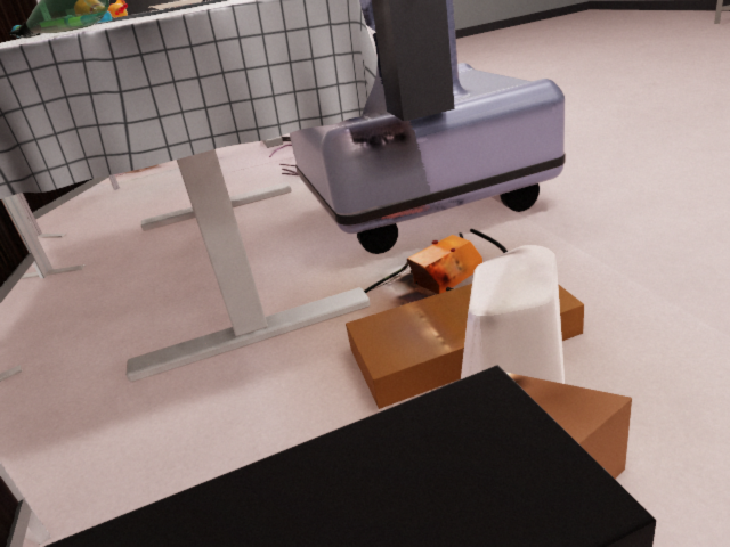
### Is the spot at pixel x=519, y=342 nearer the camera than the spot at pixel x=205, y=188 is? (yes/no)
yes

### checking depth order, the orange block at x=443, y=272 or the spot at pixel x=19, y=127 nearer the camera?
the spot at pixel x=19, y=127

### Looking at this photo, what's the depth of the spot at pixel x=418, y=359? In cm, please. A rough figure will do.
107 cm

